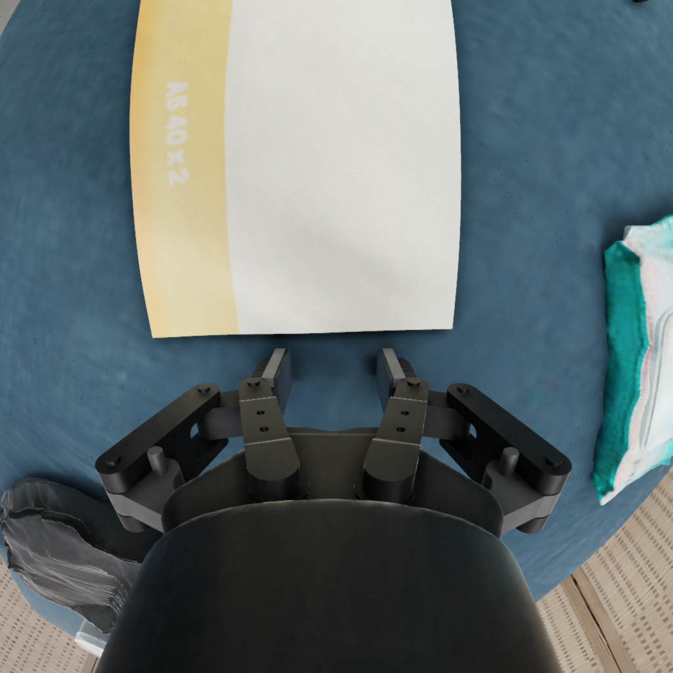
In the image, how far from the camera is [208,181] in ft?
0.454

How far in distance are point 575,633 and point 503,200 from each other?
892 mm

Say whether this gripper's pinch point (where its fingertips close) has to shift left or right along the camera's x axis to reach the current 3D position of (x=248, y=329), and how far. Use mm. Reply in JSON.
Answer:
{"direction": "left", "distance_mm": 42}

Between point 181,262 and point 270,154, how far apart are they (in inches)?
2.59

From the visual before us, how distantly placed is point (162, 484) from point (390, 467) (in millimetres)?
63

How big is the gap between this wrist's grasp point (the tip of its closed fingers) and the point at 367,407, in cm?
3.4

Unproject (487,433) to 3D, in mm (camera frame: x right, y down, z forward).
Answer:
(48, 31, 99)

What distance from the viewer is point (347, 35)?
115mm

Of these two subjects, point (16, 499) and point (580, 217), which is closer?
point (580, 217)

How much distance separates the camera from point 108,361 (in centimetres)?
17.6

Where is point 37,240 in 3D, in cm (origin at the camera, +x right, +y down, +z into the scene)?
(-18.5, -5.9, 15.0)

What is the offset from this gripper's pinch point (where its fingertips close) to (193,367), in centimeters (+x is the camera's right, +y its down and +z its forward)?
(-7.7, 0.0, 0.9)

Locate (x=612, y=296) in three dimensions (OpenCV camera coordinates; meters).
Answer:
(0.164, -0.024, 0.158)

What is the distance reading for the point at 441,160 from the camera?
13.8cm

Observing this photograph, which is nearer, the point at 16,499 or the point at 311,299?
the point at 311,299

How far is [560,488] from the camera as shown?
7.4 centimetres

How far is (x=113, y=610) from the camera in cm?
23.9

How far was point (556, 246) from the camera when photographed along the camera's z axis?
0.513ft

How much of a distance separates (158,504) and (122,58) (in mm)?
214

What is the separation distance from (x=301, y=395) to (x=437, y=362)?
75 mm

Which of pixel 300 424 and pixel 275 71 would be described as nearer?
pixel 275 71

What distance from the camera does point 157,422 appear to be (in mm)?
99

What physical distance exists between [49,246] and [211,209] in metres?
0.116

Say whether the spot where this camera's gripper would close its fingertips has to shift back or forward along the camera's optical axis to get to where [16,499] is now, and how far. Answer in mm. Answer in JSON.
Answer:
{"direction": "forward", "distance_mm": 32}

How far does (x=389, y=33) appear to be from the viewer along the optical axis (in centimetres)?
11.5
